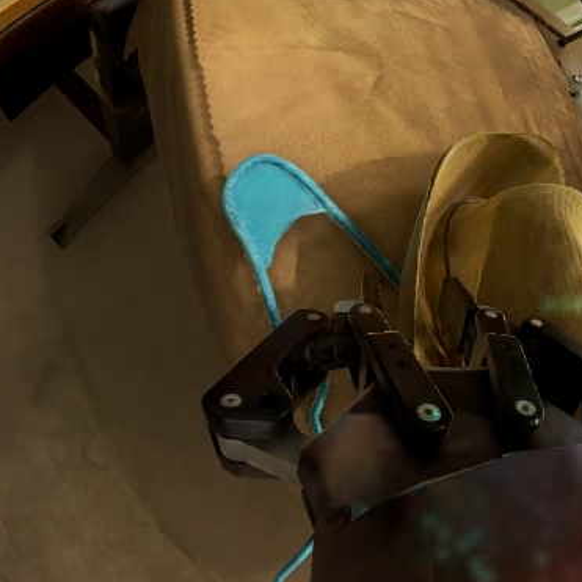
Q1. From this vantage point, how far off is the surface at (123, 578)? Use a full sentence.
A1. From the lens, the surface at (123, 578) is about 0.764 m away.

Q2. Is distance camera to the blue hanger located at (269, 193) smaller than 0.37 m? Yes or no?
A2. Yes.

Q3. Tell me the distance from the camera to the surface at (455, 301). Use a full sentence.
A3. The range from the camera to the surface at (455, 301) is 0.139 m.

Q4. Which object, the surface at (425, 419) or the surface at (38, 281), has more distance to the camera? Use a full sentence.
A4. Depth comparison of the surface at (425, 419) and the surface at (38, 281): the farther is the surface at (38, 281).

